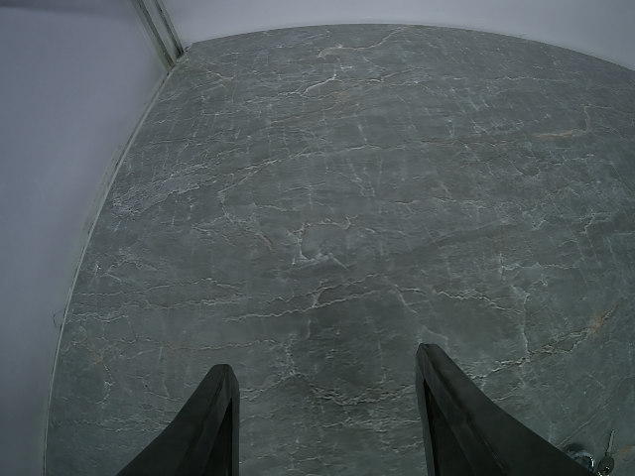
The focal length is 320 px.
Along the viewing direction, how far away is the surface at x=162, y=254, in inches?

Depth: 9.0 inches.

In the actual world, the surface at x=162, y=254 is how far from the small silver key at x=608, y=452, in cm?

Roughly 35.7 centimeters in a straight line.

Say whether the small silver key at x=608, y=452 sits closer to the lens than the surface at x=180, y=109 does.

Yes.

